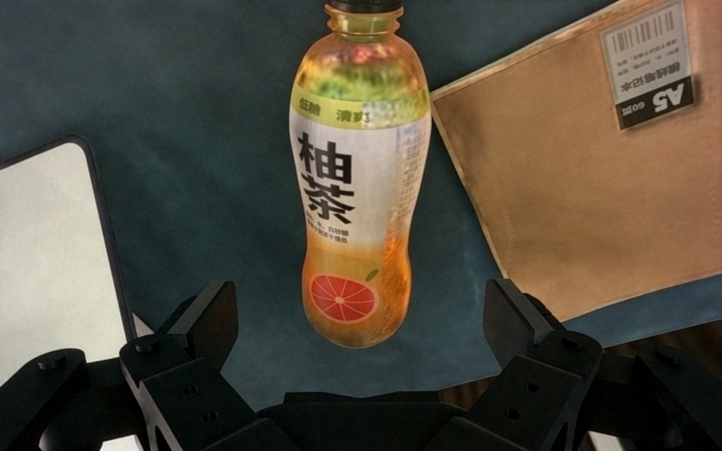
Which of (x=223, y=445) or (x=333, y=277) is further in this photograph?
(x=333, y=277)

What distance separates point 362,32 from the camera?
0.17 meters

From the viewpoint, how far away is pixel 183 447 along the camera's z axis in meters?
0.06

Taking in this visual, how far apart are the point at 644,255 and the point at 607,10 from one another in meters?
0.17

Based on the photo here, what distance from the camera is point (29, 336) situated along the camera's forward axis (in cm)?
21.3

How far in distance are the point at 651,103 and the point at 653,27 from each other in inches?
1.54

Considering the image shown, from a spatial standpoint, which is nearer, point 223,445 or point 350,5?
point 223,445

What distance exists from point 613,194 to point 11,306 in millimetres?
336

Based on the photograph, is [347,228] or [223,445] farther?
[347,228]

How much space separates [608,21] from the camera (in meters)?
0.20

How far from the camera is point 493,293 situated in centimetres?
13.7

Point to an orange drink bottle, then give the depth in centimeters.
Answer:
[370, 195], 19.1 centimeters

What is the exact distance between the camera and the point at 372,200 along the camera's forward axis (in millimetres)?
194

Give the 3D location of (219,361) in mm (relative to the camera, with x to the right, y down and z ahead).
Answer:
(-43, 41, 128)

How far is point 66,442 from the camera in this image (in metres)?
0.09

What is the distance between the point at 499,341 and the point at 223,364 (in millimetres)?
85

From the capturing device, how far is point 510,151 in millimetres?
239

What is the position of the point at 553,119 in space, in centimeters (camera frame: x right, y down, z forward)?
(10.3, -5.6, 22.8)
